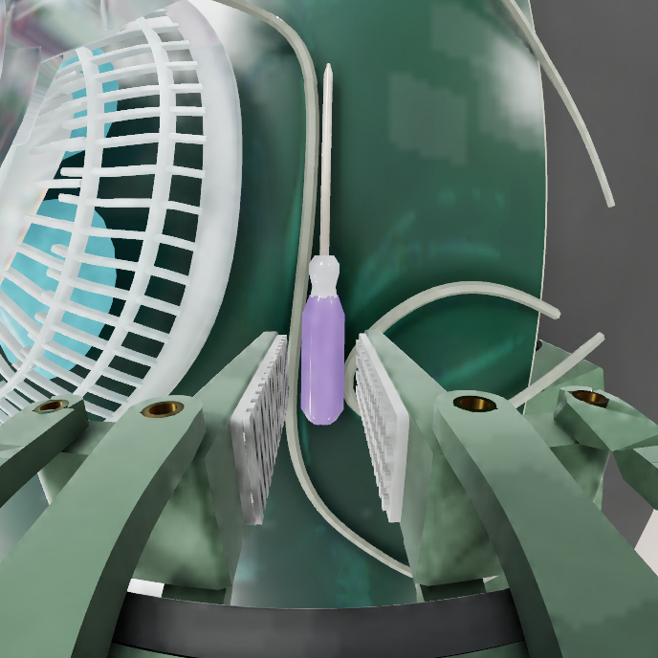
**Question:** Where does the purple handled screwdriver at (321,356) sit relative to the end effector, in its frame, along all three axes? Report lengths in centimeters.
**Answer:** Left: 0.0 cm / up: 0.1 cm / forward: 1.1 cm.

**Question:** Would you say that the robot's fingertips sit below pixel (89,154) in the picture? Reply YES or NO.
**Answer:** YES.

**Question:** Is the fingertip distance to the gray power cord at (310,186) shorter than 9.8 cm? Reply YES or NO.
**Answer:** YES.

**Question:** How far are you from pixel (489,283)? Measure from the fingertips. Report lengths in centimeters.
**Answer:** About 7.2 cm.

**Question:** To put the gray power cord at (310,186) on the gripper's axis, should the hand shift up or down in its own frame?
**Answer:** Up.

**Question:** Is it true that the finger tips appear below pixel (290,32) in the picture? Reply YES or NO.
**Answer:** YES.

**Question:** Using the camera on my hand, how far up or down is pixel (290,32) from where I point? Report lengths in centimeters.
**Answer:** Up: 12.6 cm.

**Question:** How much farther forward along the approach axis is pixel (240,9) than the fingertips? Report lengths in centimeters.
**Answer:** About 0.5 cm.

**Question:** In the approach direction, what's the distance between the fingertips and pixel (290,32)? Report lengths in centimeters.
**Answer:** About 1.7 cm.

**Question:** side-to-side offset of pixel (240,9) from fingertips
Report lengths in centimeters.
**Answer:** Left: 2.9 cm.

